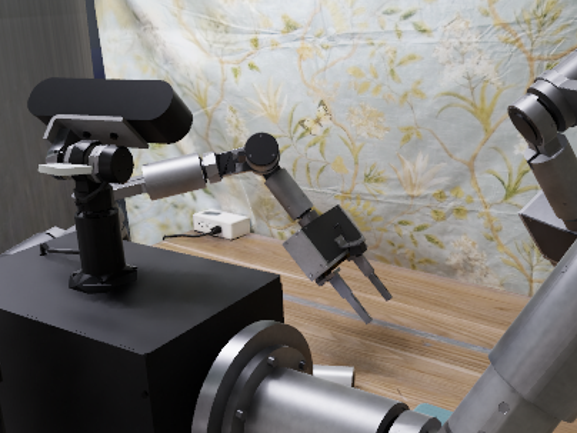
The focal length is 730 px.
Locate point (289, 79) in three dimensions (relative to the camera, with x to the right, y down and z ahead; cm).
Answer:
(0.2, -29.4, 157.4)

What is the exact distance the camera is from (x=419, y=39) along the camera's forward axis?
140.1 cm

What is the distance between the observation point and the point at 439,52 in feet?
4.548

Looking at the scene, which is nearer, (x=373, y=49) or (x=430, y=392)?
(x=430, y=392)

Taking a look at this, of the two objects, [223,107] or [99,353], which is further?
[223,107]

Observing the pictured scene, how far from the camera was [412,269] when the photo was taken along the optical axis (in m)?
1.625

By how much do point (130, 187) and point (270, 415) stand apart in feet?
2.158

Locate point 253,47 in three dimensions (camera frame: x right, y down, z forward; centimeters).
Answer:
(-7.5, -36.7, 160.2)

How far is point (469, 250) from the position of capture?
1.499m

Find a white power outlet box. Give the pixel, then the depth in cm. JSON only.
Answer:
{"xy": [224, 227], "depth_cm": 185.7}

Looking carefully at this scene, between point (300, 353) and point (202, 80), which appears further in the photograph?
point (202, 80)

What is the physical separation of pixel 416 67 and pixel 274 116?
1.169ft

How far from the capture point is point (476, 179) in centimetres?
143.1

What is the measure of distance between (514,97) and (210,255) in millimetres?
806

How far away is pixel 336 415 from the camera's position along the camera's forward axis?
55.8cm

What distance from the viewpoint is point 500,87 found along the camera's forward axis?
1.350m

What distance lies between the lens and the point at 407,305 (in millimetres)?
1445

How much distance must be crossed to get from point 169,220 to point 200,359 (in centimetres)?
148.4
